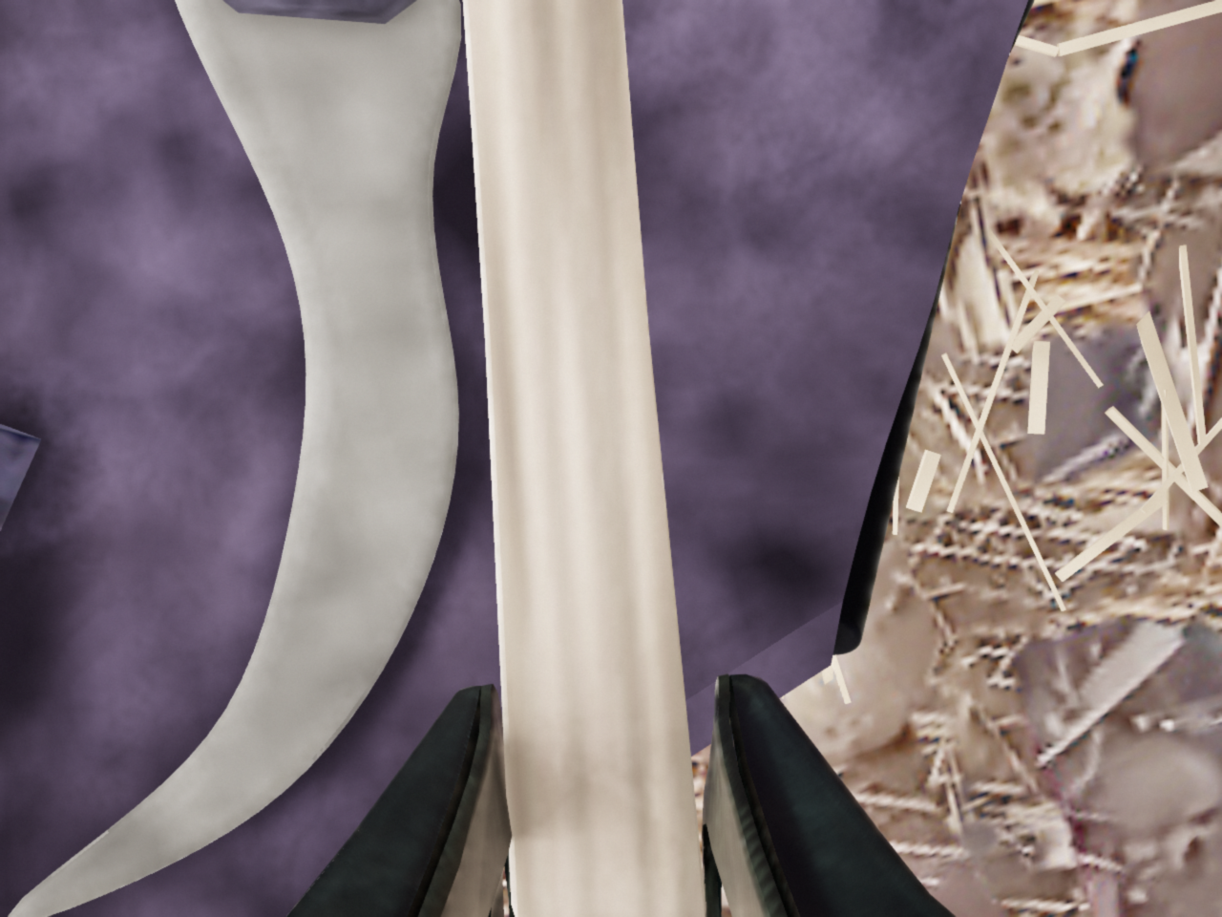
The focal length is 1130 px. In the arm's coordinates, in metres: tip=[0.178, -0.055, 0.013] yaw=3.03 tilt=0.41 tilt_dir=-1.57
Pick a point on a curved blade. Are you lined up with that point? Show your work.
Curved blade: pixel (369, 105)
Where the gripper would land: (633, 503)
Gap right in the picture ≈ -0.041 m
Gap up in the picture ≈ 0.073 m
Picture right, in the arm's axes = (cos(yaw), sin(yaw)) = (cos(3.03), sin(3.03)) = (-0.994, 0.111)
Picture up, in the arm's axes = (-sin(yaw), cos(yaw)) = (-0.111, -0.994)
Move = gap right × picture right + gap up × picture up = -0.041 × (-0.994, 0.111) + 0.073 × (-0.111, -0.994) = (0.033, -0.077) m
Target = tip + move = (0.178, -0.055) + (0.033, -0.077) = (0.211, -0.132) m
Length of the move = √(0.033² + (-0.077)²) = 0.084 m
Lined up (within 0.02 m)? 0.084 ≥ 0.02, so no
